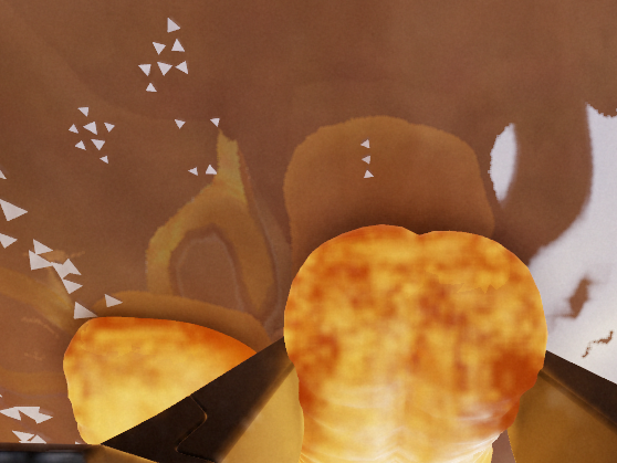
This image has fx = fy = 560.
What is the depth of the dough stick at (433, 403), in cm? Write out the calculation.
Actual size ≈ 3.6 cm
Opposite edges: (299, 403), (519, 403)
Apparent size = 519 - 299 = 220 px
Depth = focal length · actual size / apparent size = 560 · 3.6 / 220 = 9.2 cm
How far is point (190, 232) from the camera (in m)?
0.107
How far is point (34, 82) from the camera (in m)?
0.089
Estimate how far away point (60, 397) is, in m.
0.141
